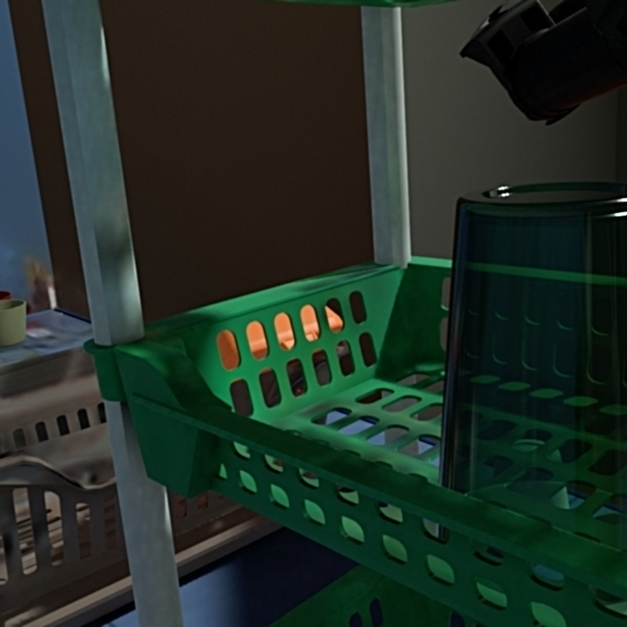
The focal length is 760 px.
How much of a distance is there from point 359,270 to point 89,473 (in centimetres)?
26.2

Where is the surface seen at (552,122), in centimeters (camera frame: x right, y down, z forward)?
(25.6, -20.5, 81.2)

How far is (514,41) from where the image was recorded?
2.365 feet

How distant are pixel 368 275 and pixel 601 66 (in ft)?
1.074

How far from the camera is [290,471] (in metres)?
0.269

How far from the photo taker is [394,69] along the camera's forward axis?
1.382ft

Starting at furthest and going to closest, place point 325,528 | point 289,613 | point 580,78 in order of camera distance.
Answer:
point 580,78 > point 289,613 > point 325,528

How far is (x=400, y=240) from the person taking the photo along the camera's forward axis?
0.445 meters

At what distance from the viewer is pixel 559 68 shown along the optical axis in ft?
2.156

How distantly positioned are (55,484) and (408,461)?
31.4cm

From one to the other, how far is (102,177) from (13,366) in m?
0.467

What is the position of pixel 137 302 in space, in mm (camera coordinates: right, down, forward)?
(-76, -5, 329)

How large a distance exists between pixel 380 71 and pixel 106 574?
47.1 cm

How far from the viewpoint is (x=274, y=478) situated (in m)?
0.279

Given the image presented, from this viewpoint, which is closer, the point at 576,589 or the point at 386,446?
the point at 576,589

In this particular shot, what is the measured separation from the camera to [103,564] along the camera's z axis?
23.65 inches

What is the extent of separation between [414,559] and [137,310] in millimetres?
162

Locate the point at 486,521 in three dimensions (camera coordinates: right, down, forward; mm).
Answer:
(45, 55, 199)

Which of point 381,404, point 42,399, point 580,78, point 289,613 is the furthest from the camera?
point 42,399

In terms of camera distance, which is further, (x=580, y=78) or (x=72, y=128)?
(x=580, y=78)

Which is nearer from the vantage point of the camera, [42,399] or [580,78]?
[580,78]

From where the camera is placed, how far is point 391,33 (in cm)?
41.6

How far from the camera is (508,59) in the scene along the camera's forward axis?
72.3 cm
